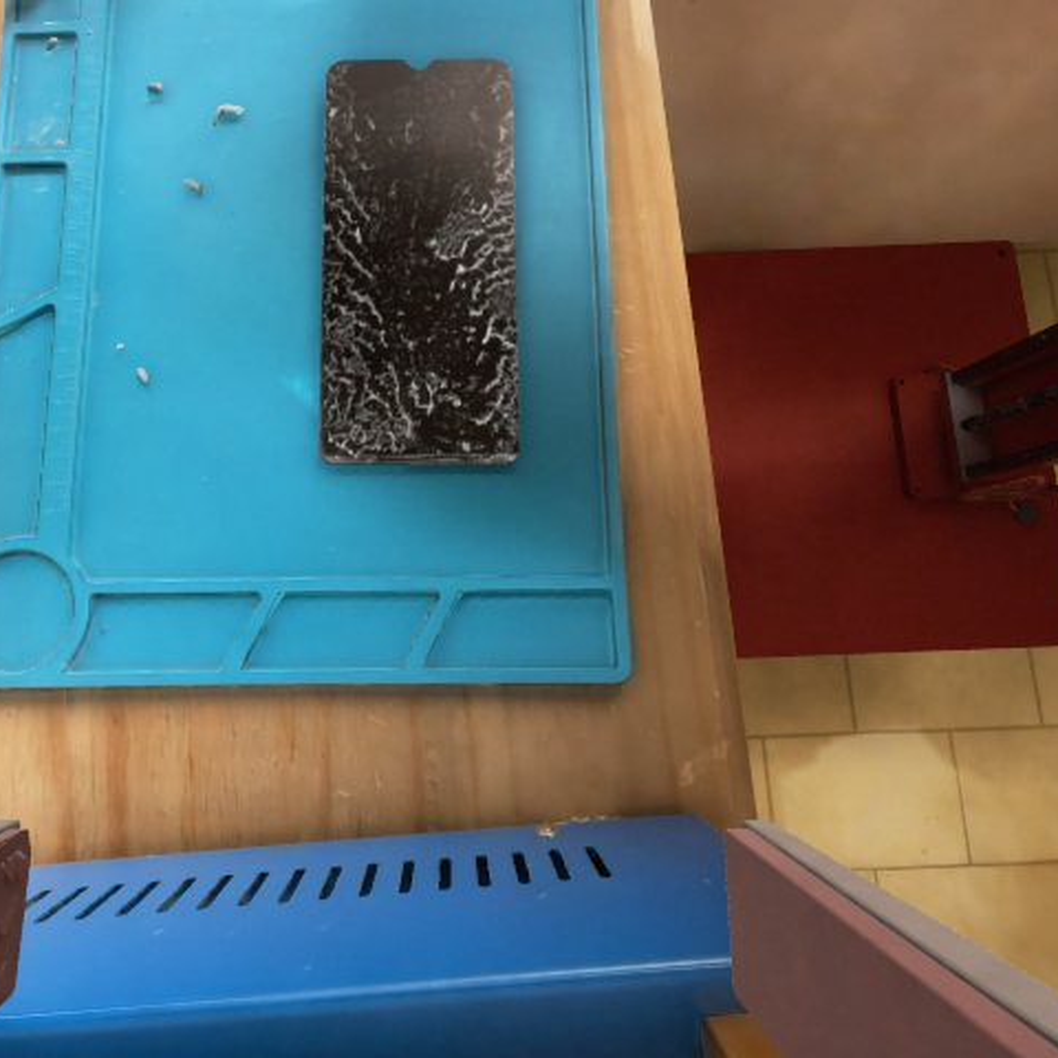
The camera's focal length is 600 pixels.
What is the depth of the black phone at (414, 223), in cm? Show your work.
True size ≈ 15.7 cm
Edges: (412, 68), (419, 462)
Apparent size = √((419 - 412)² + (462 - 68)²) = 394 px
Depth = focal length · true size / apparent size = 600 · 15.7 / 394 = 23.9 cm
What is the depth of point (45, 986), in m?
0.125
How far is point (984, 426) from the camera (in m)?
0.756
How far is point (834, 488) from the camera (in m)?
0.803
